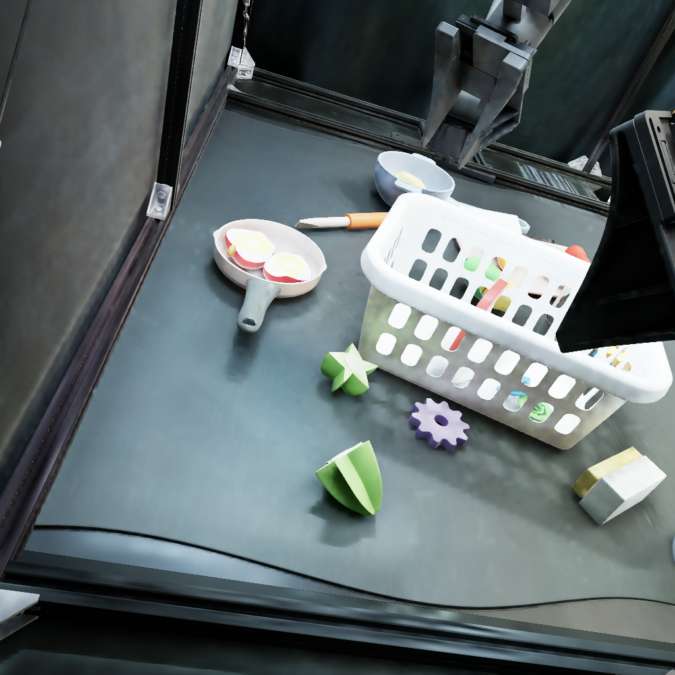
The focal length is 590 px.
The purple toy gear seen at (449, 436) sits 503 mm from the camera.
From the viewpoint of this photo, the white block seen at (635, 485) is 482 mm away.
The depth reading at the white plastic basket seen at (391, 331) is 520 mm.
